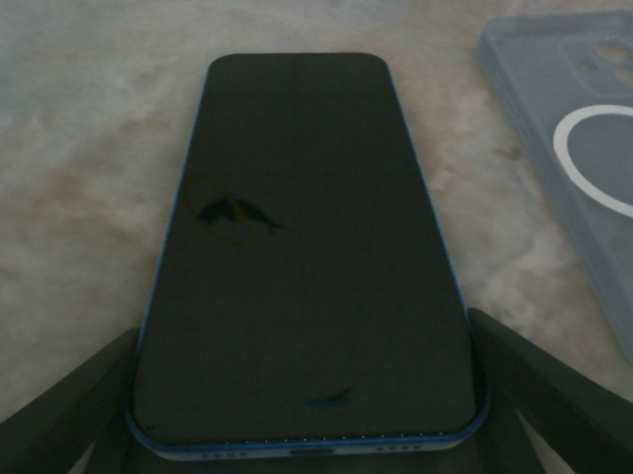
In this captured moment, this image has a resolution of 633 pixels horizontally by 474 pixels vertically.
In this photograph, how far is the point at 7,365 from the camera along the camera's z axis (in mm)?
107

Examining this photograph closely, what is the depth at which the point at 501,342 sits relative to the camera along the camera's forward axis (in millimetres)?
77

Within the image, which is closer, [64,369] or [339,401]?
[339,401]

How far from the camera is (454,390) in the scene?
79 millimetres

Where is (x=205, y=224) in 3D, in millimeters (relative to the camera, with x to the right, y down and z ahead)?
(-29, -3, 106)

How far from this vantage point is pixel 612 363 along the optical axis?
0.357ft

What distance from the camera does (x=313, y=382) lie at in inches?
3.14

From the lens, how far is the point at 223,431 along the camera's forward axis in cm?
7.4

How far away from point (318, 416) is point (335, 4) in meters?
0.195

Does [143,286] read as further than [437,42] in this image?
No

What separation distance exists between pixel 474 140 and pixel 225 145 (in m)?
0.091

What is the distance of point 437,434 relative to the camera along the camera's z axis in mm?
74

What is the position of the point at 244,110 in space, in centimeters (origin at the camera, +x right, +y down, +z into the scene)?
(-2.5, -4.3, 13.9)

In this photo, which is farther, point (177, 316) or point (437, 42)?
point (437, 42)

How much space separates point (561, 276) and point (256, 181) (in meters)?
0.094

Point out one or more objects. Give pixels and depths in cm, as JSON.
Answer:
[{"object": "phone", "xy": [324, 323], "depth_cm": 8.8}]

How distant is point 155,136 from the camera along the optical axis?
6.03 inches

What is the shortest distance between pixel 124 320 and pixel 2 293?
3.8 cm
